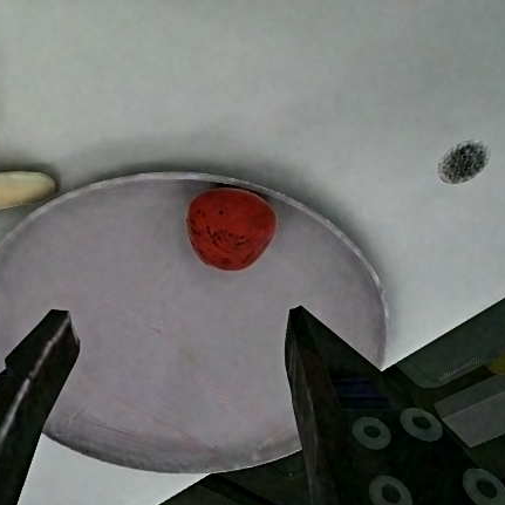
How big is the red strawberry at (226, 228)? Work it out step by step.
Real size ≈ 4.4 cm
Edge pixels: (186, 218), (272, 240)
Size in the image = √((272 − 186)² + (240 − 218)²) = 89 px
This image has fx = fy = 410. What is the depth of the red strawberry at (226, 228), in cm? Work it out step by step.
Depth = focal length × real size ÷ size in the image = 410 × 4.4 ÷ 89 = 20.3 cm
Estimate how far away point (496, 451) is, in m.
1.41
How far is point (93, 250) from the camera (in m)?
0.24
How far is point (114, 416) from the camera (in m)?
0.33
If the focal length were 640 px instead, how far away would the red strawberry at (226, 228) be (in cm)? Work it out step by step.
Depth = focal length × real size ÷ size in the image = 640 × 4.4 ÷ 89 = 31.6 cm
